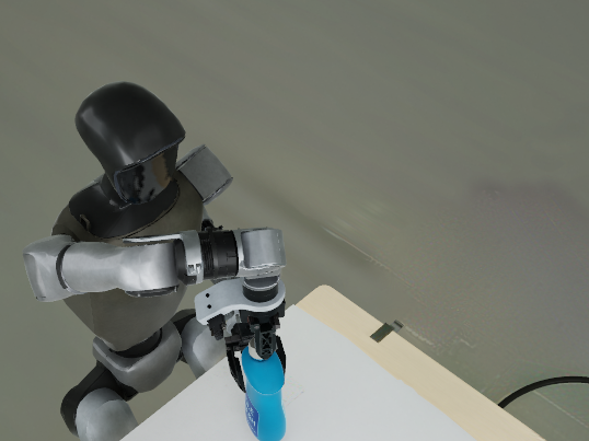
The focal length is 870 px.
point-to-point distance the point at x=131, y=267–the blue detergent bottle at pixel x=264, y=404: 1.2ft
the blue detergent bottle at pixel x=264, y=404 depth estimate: 4.2ft
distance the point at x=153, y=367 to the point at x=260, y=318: 1.3ft
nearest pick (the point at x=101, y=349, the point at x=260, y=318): the point at x=260, y=318
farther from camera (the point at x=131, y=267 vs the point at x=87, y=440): the point at x=87, y=440
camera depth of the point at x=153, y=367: 4.8ft
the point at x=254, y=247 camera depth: 3.4ft
